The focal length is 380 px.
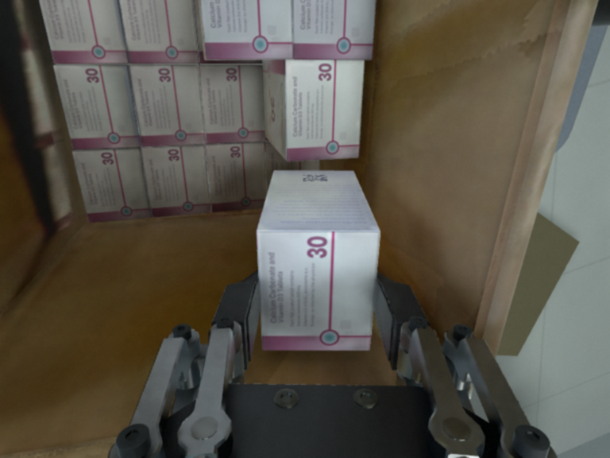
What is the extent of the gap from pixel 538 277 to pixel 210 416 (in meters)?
1.279

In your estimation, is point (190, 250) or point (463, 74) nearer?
point (463, 74)

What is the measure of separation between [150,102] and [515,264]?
0.278 meters

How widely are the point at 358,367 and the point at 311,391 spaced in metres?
0.091

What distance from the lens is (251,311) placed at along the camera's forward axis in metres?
0.142

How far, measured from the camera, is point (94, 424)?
5.71 inches

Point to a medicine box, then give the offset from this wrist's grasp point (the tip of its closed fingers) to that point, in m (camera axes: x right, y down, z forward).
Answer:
(325, 123), offset (0.008, -0.088, 0.058)

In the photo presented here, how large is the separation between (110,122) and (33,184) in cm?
7.7

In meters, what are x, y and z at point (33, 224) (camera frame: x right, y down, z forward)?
(-0.176, -0.003, 0.250)

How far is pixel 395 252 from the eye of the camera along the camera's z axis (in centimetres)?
23.2

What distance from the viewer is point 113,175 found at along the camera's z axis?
317mm

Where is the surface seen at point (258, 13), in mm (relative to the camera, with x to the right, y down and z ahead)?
(-26, -120, 214)

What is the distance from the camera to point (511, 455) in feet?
0.242

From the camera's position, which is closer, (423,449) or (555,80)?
(423,449)

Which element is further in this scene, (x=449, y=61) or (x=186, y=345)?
(x=449, y=61)

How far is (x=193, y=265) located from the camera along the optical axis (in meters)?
0.269

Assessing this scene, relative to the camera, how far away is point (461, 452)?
0.074 m

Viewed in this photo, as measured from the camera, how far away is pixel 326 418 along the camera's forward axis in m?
0.090
